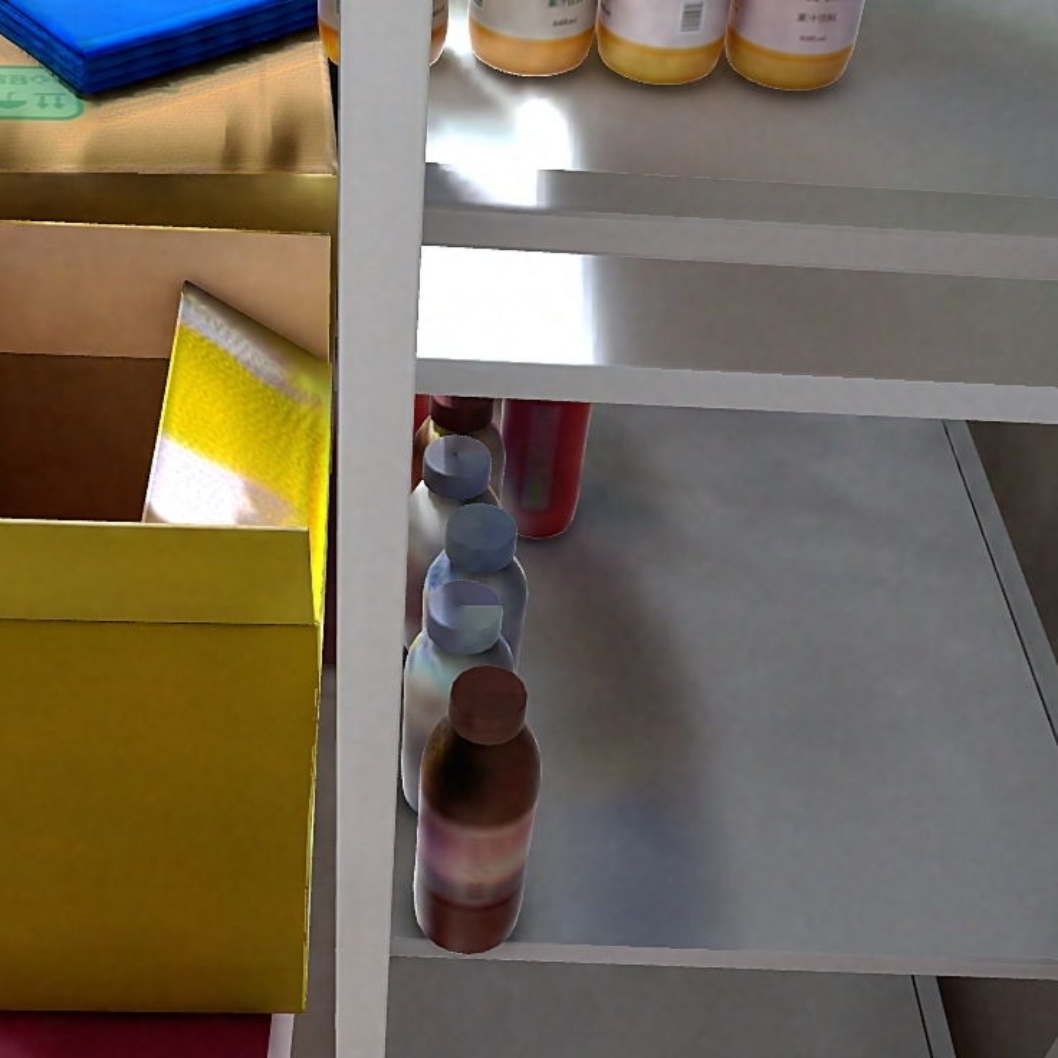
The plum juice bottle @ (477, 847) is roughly 6 cm across.
